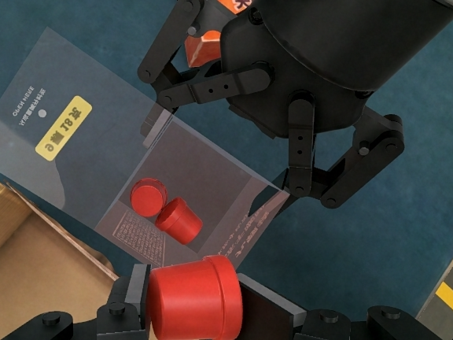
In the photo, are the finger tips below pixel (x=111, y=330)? No.
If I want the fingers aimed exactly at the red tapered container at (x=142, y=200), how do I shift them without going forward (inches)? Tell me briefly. Approximately 1.1 inches to the left and 0.2 inches up.
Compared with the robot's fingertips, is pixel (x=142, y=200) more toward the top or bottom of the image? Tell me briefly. Pixel (x=142, y=200) is nearer the top of the image than the robot's fingertips.
